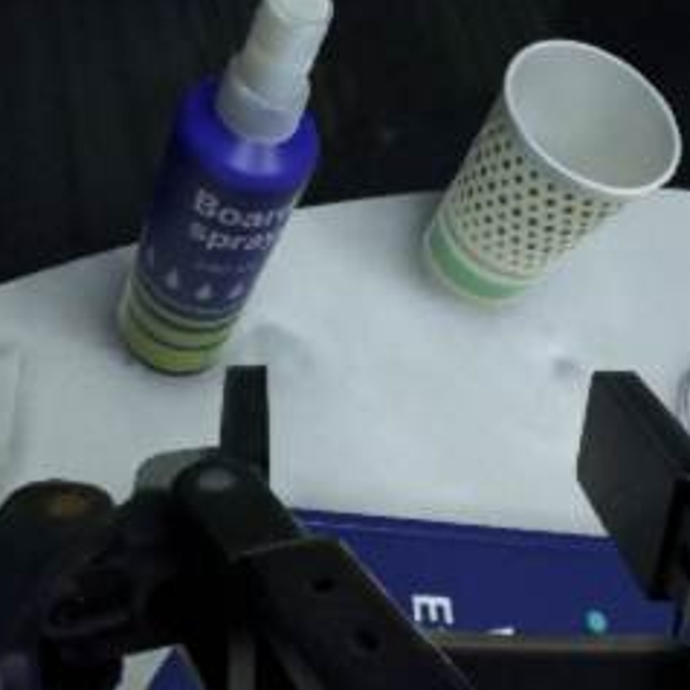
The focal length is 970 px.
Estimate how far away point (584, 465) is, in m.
0.169
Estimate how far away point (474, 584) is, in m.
0.377
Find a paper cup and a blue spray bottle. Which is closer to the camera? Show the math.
Paper cup: pixel (584, 102), depth ~ 46.7 cm
Blue spray bottle: pixel (215, 178), depth ~ 32.2 cm
Comparison: 32.2 < 46.7
Answer: blue spray bottle
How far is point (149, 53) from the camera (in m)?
1.552
